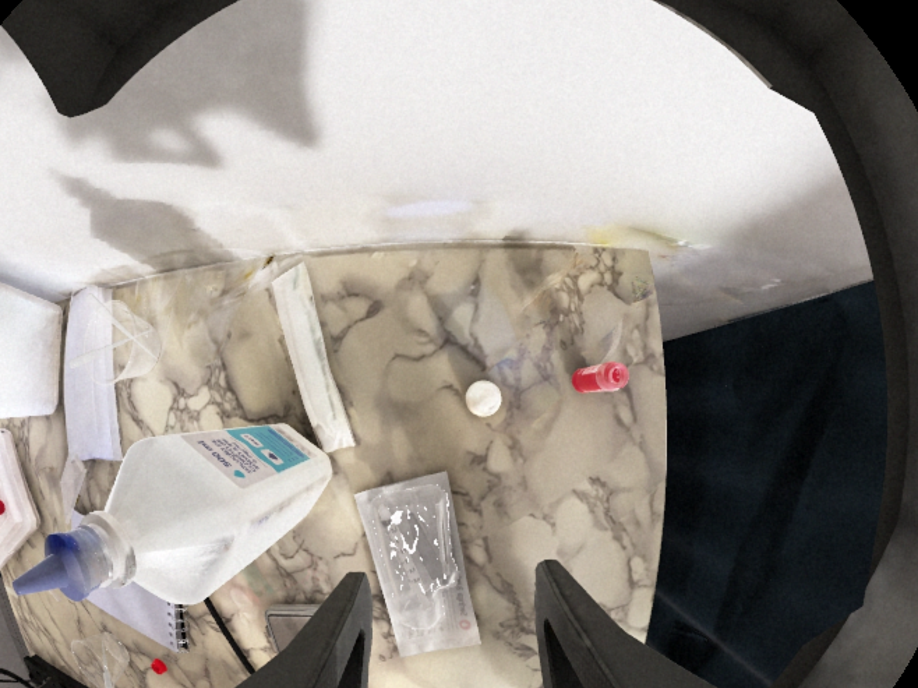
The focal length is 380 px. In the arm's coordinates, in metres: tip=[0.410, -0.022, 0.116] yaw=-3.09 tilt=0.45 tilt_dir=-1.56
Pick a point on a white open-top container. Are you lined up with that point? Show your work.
White open-top container: at (0, 376)
Going straight down, the gripper lands at: (438, 467)
Gap right in the picture ≈ -0.403 m
Gap up in the picture ≈ 0.078 m
Picture right, in the arm's axes = (cos(yaw), sin(yaw)) = (cos(-3.09), sin(-3.09)) = (-0.999, -0.052)
Picture up, in the arm's axes = (-sin(yaw), cos(yaw)) = (0.052, -0.999)
Move = gap right × picture right + gap up × picture up = -0.403 × (-0.999, -0.052) + 0.078 × (0.052, -0.999) = (0.407, -0.057) m
New position = tip + move = (0.410, -0.022) + (0.407, -0.057) = (0.817, -0.079) m
Distance to move = √(0.407² + (-0.057)²) = 0.411 m
Lined up (within 0.02 m)? 0.411 ≥ 0.02, so no
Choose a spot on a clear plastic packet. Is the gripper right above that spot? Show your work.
Clear plastic packet: at (406, 578)
Going straight down, the gripper lands at: (438, 467)
Gap right in the picture ≈ -0.026 m
Gap up in the picture ≈ -0.080 m
Picture right, in the arm's axes = (cos(yaw), sin(yaw)) = (cos(-3.09), sin(-3.09)) = (-0.999, -0.052)
Picture up, in the arm's axes = (-sin(yaw), cos(yaw)) = (0.052, -0.999)
Move = gap right × picture right + gap up × picture up = -0.026 × (-0.999, -0.052) + (-0.080) × (0.052, -0.999) = (0.022, 0.081) m
New position = tip + move = (0.410, -0.022) + (0.022, 0.081) = (0.432, 0.059) m
Distance to move = √(0.022² + 0.081²) = 0.084 m
Lined up (within 0.02 m)? 0.084 ≥ 0.02, so no
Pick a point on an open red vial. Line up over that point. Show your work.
Open red vial: at (592, 380)
Going straight down, the gripper lands at: (438, 467)
Gap right in the picture ≈ 0.103 m
Gap up in the picture ≈ 0.057 m
Picture right, in the arm's axes = (cos(yaw), sin(yaw)) = (cos(-3.09), sin(-3.09)) = (-0.999, -0.052)
Picture up, in the arm's axes = (-sin(yaw), cos(yaw)) = (0.052, -0.999)
Move = gap right × picture right + gap up × picture up = 0.103 × (-0.999, -0.052) + 0.057 × (0.052, -0.999) = (-0.100, -0.062) m
New position = tip + move = (0.410, -0.022) + (-0.100, -0.062) = (0.310, -0.084) m
Distance to move = √((-0.100)² + (-0.062)²) = 0.118 m
Lined up already (within 0.02 m)? 0.118 ≥ 0.02, so no
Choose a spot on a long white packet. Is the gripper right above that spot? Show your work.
Long white packet: at (297, 306)
Going straight down, the gripper lands at: (438, 467)
Gap right in the picture ≈ -0.101 m
Gap up in the picture ≈ 0.122 m
Picture right, in the arm's axes = (cos(yaw), sin(yaw)) = (cos(-3.09), sin(-3.09)) = (-0.999, -0.052)
Picture up, in the arm's axes = (-sin(yaw), cos(yaw)) = (0.052, -0.999)
Move = gap right × picture right + gap up × picture up = -0.101 × (-0.999, -0.052) + 0.122 × (0.052, -0.999) = (0.107, -0.117) m
New position = tip + move = (0.410, -0.022) + (0.107, -0.117) = (0.517, -0.139) m
Distance to move = √(0.107² + (-0.117)²) = 0.159 m
Lined up (within 0.02 m)? 0.159 ≥ 0.02, so no
